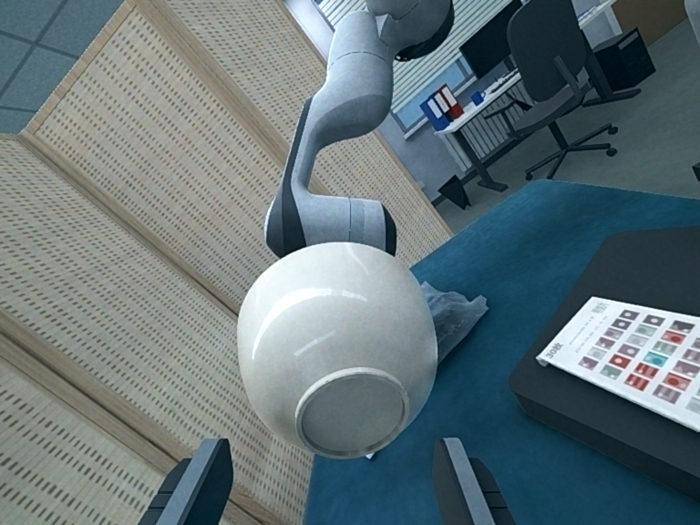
How far back from the cream bowl at [303, 345] is the white box at [635, 353] along the optical axis? Round it. Spell it out. Answer: six inches
If you measured from the camera, would the point at [395, 25] or the point at [392, 279] be closer? Answer: the point at [392, 279]
distance camera the point at [27, 205]
Round it. Spell it out. Answer: twenty-eight inches
Which is nearest the camera out of the point at [442, 333] and the point at [262, 305]? Answer: the point at [262, 305]
From where this photo was taken, how far away is the point at [218, 392]? Round it. Spell it out. Answer: thirty-one inches
